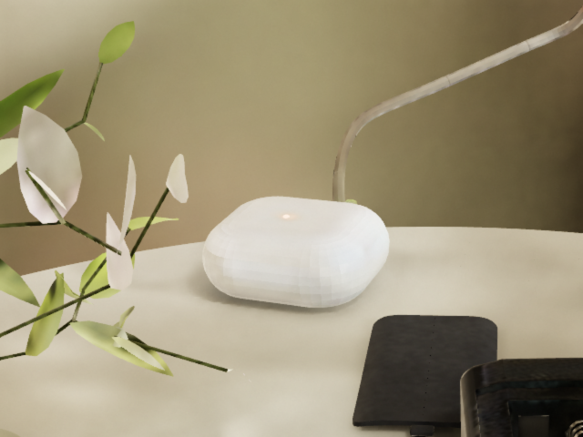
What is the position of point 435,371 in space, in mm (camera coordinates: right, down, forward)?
(38, 40, 322)

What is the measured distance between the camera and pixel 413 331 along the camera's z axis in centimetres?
34.4

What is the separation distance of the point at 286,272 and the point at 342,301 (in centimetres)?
1.9

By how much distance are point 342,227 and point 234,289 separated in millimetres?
37

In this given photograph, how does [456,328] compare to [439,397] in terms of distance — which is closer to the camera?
[439,397]

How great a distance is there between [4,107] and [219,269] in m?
0.217

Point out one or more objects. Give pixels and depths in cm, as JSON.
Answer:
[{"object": "charging cable", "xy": [438, 82], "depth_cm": 48.3}, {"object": "matte black battery cover", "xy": [402, 357], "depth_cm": 33.1}, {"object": "white earbud case", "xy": [255, 259], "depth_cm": 36.3}, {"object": "leafy plant", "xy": [55, 177], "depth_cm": 12.7}]

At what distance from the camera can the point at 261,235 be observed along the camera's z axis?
0.367 meters

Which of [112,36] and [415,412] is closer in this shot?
[112,36]

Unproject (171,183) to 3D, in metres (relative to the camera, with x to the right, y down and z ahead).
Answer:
(-0.014, -0.004, 0.145)

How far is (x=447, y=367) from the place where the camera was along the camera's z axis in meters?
0.324

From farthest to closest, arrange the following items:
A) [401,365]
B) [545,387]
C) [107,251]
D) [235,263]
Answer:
[235,263] > [401,365] > [545,387] > [107,251]

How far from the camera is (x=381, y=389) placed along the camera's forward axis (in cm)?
31.6

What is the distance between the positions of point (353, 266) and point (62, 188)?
0.769 feet

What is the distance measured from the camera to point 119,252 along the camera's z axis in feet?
0.447

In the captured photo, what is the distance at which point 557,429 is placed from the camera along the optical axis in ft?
0.903

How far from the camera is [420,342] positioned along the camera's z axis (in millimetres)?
337

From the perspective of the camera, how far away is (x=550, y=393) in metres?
0.275
